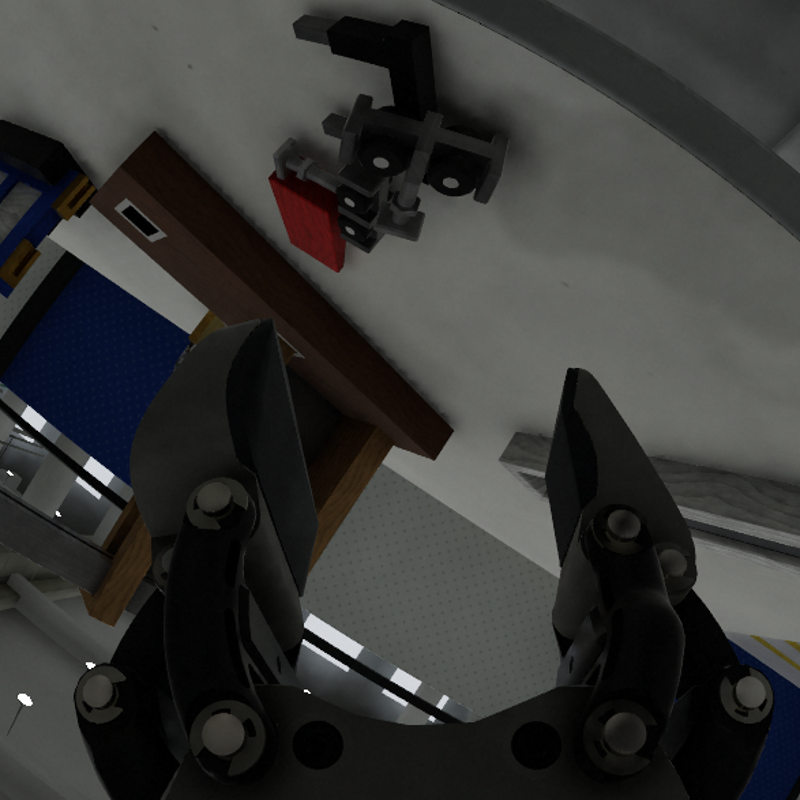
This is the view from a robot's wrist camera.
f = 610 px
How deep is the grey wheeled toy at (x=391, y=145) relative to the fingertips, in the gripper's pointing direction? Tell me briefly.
About 1.8 in along the axis.
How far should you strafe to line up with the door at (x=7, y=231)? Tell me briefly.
Around 11.6 in to the left.
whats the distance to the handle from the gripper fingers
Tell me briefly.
Around 3.0 in, I'd say.
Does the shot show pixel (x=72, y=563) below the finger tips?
Yes.
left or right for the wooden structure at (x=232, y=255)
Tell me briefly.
The wooden structure at (x=232, y=255)? left.
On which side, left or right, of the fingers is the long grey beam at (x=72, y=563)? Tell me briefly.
Left!
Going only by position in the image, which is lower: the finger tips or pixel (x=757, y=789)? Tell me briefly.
Pixel (x=757, y=789) is lower in the image.
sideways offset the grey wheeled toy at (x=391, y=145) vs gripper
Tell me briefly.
About 0.3 in to the left, I think.
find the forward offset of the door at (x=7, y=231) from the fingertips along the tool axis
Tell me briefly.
Approx. 9.4 in.
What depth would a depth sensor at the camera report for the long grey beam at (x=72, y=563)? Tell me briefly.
The depth is 11.6 in.
